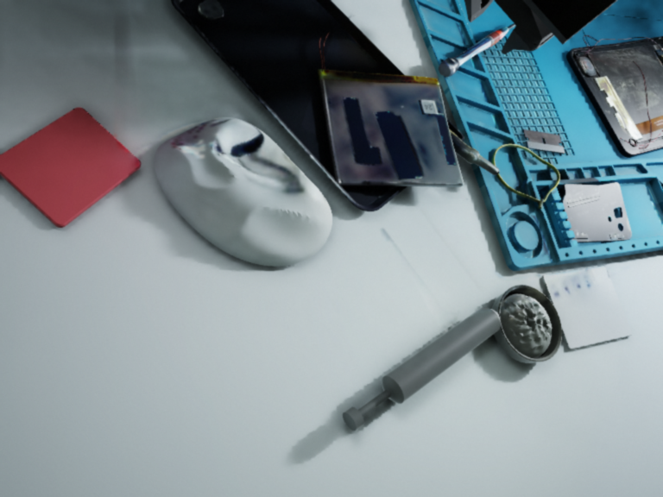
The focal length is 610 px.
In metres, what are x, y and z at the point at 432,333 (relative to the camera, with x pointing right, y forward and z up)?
(0.067, 0.404, -0.057)

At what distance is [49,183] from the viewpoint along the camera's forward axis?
0.34m

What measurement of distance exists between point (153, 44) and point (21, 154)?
11.9cm

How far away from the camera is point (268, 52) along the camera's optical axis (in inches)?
17.19

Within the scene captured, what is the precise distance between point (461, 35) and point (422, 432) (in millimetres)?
338

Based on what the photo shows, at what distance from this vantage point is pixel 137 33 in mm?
403

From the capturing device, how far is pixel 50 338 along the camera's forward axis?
12.37 inches

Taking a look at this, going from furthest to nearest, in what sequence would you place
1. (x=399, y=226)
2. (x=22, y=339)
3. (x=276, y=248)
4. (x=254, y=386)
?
(x=399, y=226) → (x=276, y=248) → (x=254, y=386) → (x=22, y=339)

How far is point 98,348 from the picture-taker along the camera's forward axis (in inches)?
12.65

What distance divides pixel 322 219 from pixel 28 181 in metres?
0.17

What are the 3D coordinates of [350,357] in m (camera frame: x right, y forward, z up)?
(0.012, 0.375, -0.067)

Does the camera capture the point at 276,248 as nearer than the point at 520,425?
Yes

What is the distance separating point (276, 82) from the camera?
42.9 cm

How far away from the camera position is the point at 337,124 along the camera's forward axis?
42.9cm

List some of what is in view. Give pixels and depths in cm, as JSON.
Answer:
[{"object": "small screwdriver", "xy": [485, 43], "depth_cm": 51.3}, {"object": "grey desoldering pump", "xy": [398, 379], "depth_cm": 36.1}, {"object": "flat battery", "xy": [379, 123], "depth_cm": 43.8}, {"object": "white card", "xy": [592, 302], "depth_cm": 46.6}, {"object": "flat red rectangle", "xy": [47, 166], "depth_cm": 34.3}]

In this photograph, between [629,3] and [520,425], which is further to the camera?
[629,3]

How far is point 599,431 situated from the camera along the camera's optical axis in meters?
0.43

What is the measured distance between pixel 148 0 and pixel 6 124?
0.444 feet
